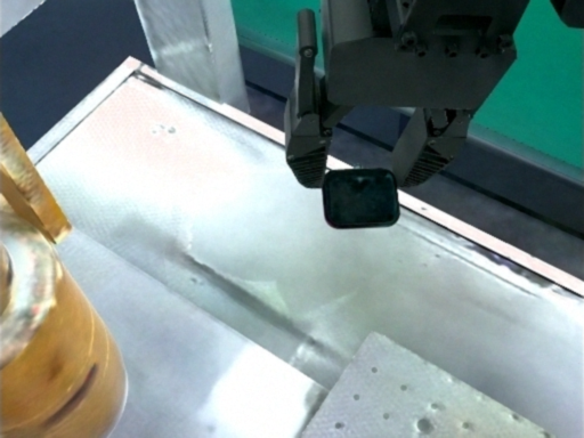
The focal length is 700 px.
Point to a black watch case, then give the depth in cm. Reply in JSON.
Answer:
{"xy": [346, 204], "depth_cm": 42.8}

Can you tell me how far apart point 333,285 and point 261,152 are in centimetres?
13.3

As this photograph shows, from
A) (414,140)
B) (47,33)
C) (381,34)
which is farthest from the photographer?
(47,33)

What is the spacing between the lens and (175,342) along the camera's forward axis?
440mm

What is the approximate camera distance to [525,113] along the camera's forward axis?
0.512 meters

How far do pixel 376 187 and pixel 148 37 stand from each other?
0.848 feet

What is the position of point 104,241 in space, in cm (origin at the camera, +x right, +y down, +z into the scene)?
(-14.0, 1.7, 52.2)

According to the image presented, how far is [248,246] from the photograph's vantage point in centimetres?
51.1

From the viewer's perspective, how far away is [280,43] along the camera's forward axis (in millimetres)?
570

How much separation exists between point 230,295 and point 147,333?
0.070 metres

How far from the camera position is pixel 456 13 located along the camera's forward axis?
0.796 feet

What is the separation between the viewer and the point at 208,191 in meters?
0.541

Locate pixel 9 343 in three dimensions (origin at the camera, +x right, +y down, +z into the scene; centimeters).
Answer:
(-8.8, 3.9, 21.7)

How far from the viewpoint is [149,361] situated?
43.4 cm

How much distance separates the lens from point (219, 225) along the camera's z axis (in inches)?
20.58

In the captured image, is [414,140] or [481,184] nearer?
[414,140]

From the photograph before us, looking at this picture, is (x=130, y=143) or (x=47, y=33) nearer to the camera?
(x=130, y=143)

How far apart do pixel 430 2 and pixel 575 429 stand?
30.2 centimetres
